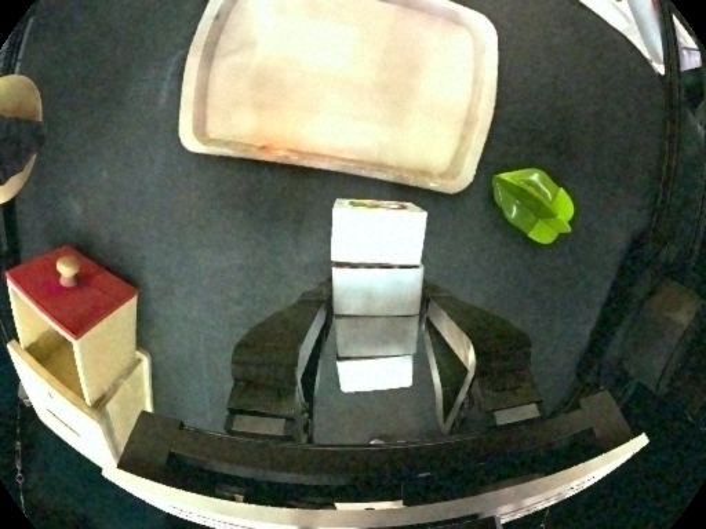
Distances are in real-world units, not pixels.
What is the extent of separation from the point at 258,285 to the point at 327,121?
0.136 m

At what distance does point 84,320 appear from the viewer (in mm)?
144

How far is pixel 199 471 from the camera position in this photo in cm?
6.7

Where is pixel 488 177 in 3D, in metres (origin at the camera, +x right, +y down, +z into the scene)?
(0.104, -0.067, 0.193)

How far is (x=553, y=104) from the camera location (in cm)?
17.0

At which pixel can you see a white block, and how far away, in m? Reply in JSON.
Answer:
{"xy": [364, 340], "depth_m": 0.124}

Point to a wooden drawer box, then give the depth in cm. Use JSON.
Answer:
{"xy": [54, 309], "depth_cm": 12.9}

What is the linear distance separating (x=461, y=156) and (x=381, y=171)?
5.9 centimetres

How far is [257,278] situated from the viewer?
21.9 centimetres

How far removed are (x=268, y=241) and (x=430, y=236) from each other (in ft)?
0.404

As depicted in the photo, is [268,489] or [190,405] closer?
[268,489]

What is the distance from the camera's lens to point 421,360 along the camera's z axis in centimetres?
25.1

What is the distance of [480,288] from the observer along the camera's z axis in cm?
22.6

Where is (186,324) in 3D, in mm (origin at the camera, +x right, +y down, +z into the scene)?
(-157, 57, 234)

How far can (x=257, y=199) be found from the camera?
0.646 feet

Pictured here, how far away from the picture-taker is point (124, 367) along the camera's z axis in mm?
213

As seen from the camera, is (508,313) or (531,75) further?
(508,313)

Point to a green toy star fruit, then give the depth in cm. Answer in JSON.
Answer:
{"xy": [549, 226], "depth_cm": 17.8}

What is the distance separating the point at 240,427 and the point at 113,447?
27.6 centimetres

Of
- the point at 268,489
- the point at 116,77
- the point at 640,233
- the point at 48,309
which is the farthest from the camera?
the point at 640,233
